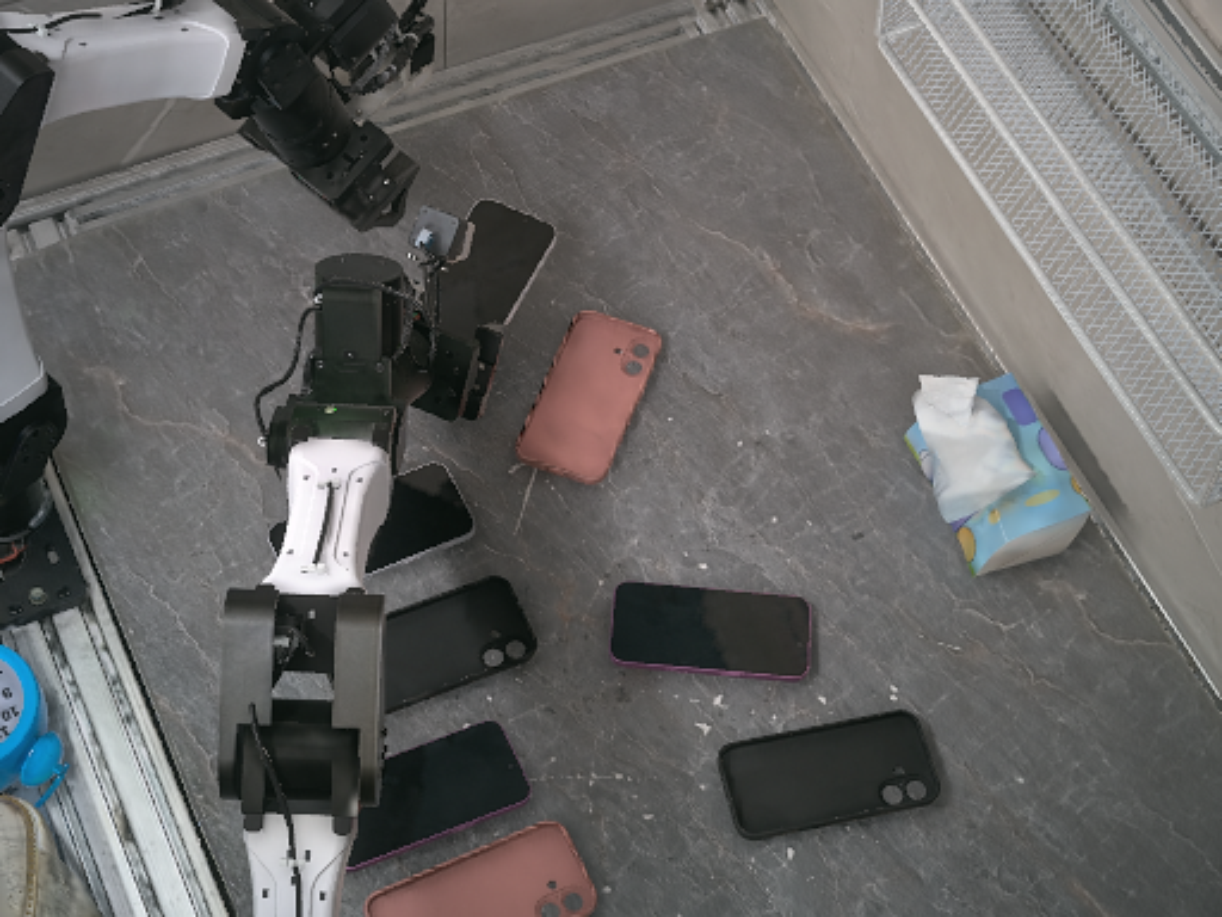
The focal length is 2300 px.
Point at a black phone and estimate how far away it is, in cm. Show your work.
Location: (762, 631)
Edge pixels: (611, 622), (808, 640)
Span in pixels = sqrt((808 - 611)^2 + (640 - 622)^2) = 198 px
Actual span ≈ 14.6 cm
Distance from the camera = focal length * actual span / span in pixels = 2300 * 14.6 / 198 = 169.6 cm
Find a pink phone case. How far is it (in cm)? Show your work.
Location: (600, 380)
Edge pixels: (544, 377), (632, 416)
Span in pixels = sqrt((632 - 544)^2 + (416 - 377)^2) = 96 px
Actual span ≈ 7.7 cm
Distance from the camera = focal length * actual span / span in pixels = 2300 * 7.7 / 96 = 184.5 cm
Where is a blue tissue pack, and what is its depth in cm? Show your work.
Location: (1020, 512)
Edge pixels: (946, 377), (1040, 558)
Span in pixels = sqrt((1040 - 946)^2 + (558 - 377)^2) = 204 px
Actual span ≈ 15.4 cm
Distance from the camera = focal length * actual span / span in pixels = 2300 * 15.4 / 204 = 173.6 cm
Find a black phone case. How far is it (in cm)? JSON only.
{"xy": [416, 638], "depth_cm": 169.0}
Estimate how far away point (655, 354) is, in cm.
182.5
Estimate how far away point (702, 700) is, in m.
1.677
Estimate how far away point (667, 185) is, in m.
1.934
